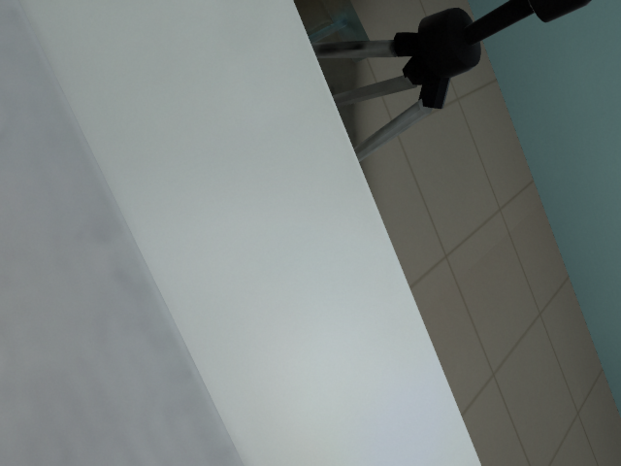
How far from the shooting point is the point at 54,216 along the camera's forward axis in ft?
1.215

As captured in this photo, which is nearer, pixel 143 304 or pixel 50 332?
pixel 50 332

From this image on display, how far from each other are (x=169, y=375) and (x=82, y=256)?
9.1cm

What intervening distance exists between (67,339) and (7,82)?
0.495 feet

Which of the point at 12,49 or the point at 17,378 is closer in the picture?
the point at 17,378

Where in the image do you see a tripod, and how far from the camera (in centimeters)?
(457, 52), 62.3 centimeters

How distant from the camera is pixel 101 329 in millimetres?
377

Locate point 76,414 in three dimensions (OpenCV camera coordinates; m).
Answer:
(-0.131, 0.101, 0.357)

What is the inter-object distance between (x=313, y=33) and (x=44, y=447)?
1.785 metres

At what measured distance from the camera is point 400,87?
2.354 ft

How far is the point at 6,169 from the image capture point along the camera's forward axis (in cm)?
35.6

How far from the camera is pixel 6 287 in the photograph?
34.4cm

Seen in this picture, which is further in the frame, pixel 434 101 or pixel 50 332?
pixel 434 101

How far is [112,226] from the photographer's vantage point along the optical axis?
0.394m

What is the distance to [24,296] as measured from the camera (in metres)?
0.350

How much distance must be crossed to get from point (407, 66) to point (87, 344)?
0.474 metres

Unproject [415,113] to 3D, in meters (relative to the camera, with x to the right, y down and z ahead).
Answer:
(0.110, -0.126, 0.671)

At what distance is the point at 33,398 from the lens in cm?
34.3
